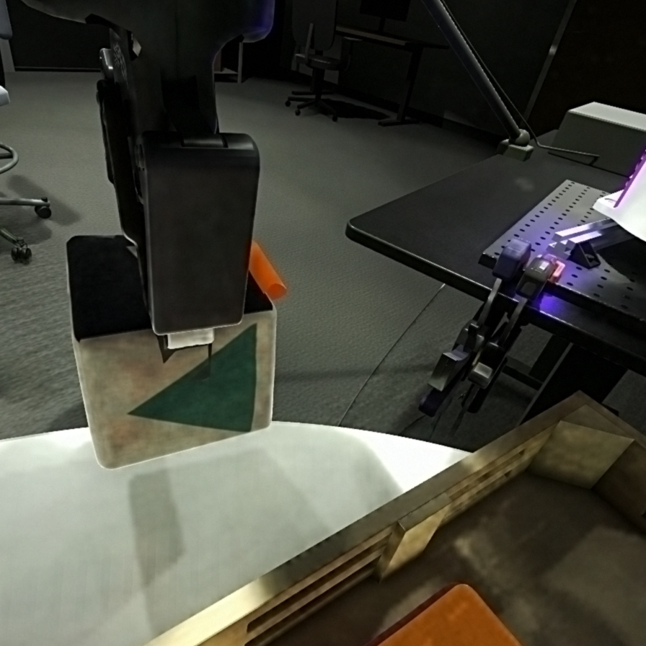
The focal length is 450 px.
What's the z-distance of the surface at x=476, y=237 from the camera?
about 55.2 cm

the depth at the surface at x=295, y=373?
about 141.9 cm

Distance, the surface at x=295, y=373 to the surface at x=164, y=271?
about 131.5 cm

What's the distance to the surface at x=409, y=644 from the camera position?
about 13.1 cm

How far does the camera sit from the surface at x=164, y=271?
about 11.7 cm

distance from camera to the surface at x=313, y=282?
about 188.5 cm

